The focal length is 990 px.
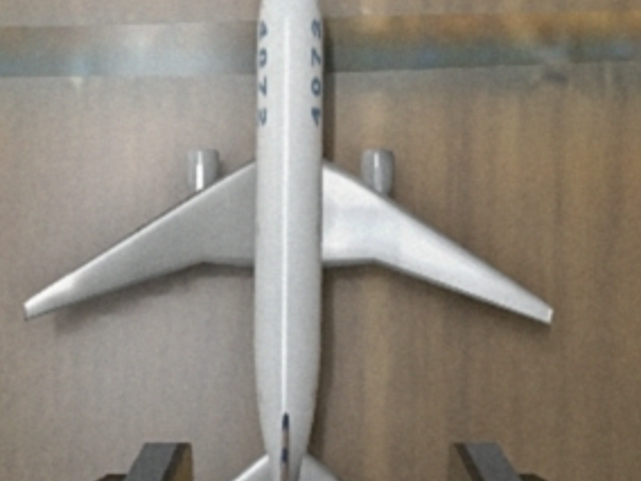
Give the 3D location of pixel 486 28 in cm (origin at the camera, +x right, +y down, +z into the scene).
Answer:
(4.4, -5.7, 26.4)

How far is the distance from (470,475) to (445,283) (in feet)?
0.370

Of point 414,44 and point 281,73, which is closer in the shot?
point 281,73

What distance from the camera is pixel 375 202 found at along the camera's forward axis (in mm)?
247

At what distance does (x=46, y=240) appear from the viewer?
25.9 cm

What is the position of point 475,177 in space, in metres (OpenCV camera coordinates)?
(0.041, -0.017, 0.261)

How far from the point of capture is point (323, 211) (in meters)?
0.247

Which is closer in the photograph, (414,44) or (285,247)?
(285,247)

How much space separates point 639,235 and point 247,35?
0.382ft

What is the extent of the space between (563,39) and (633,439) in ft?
0.349

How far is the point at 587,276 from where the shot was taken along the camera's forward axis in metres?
0.260

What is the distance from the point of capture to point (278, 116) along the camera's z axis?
0.782ft

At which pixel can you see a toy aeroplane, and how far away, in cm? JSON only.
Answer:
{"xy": [290, 211], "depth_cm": 23.7}

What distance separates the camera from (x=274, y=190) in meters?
0.238

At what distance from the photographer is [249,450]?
257 mm

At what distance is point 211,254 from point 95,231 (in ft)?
0.114

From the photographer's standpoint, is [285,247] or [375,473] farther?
[375,473]

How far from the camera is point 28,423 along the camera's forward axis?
0.257 meters
